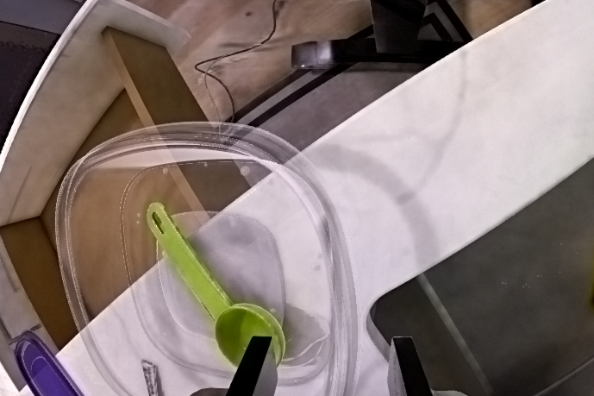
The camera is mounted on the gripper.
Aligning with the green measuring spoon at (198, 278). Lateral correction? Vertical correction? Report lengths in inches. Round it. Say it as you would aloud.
left three inches, then up zero inches

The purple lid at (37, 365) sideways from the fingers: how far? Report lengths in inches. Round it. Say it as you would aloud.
left fifteen inches

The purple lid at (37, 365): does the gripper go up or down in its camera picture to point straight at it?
down

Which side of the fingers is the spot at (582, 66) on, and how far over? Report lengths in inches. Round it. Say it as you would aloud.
right five inches

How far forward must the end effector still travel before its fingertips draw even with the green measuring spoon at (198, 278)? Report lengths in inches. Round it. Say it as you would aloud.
two inches

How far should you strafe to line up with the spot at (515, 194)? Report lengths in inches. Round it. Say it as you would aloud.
right four inches

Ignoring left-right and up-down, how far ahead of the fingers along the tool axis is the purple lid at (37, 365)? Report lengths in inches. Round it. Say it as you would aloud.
four inches

